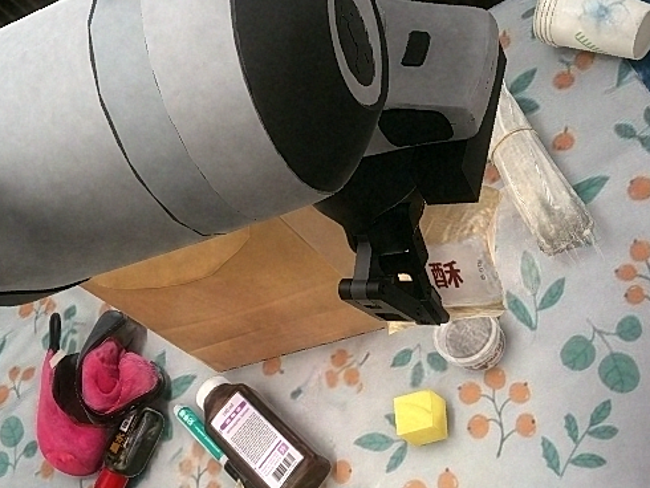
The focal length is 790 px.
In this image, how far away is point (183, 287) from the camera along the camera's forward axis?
26.74 inches

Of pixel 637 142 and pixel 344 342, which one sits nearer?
pixel 637 142

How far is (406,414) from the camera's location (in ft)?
2.239

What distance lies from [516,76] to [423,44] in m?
0.524

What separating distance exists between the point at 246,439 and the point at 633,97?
49.2cm

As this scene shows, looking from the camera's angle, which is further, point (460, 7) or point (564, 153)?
point (564, 153)

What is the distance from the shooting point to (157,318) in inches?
29.62

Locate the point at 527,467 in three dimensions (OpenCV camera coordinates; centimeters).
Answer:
(16.5, 18.2, 64.5)

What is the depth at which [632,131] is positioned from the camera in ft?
2.413

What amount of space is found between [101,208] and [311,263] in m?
0.426

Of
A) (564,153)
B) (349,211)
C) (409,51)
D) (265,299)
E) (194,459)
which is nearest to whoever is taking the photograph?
(409,51)

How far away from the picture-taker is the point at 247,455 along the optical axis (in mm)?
741

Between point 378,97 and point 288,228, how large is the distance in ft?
1.206

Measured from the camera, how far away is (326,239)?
2.295 ft

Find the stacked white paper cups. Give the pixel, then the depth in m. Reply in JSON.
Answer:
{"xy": [598, 25], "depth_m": 0.749}

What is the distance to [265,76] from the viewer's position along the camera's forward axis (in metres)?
0.227

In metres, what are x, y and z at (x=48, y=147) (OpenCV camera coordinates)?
(-0.085, -0.030, 0.246)

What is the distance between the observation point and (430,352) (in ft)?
2.427

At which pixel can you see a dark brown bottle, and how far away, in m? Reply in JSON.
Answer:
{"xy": [251, 427], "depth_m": 0.753}
